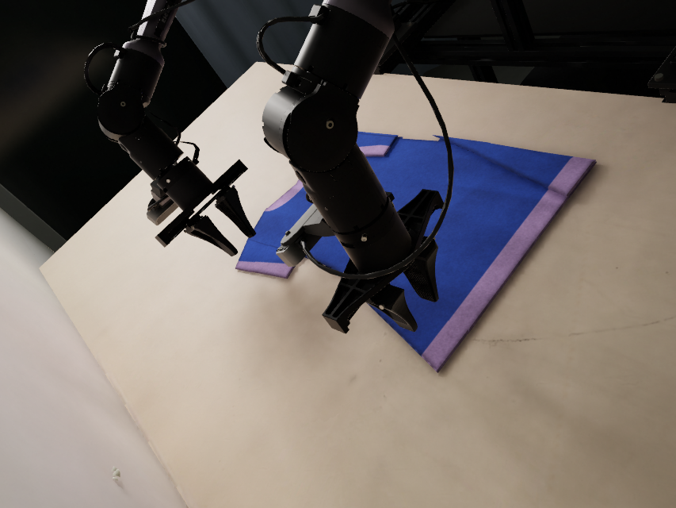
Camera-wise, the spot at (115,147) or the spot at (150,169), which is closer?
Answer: the spot at (150,169)
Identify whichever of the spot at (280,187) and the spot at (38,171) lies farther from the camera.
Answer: The spot at (38,171) sits farther back.
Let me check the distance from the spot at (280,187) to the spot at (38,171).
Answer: I'd say 115.5 centimeters.
